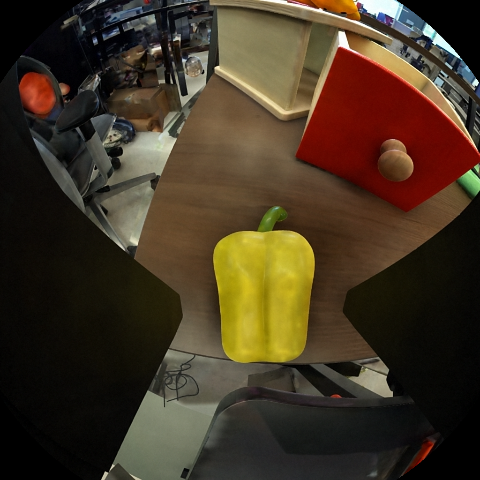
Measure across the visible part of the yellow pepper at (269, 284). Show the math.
Physical size ≈ 3.8 cm
Edges: (218, 290), (312, 280)
Apparent size = √((312 - 218)² + (290 - 280)²) = 95 px
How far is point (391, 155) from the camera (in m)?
0.079
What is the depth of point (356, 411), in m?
0.066
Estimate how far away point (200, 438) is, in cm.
55.8
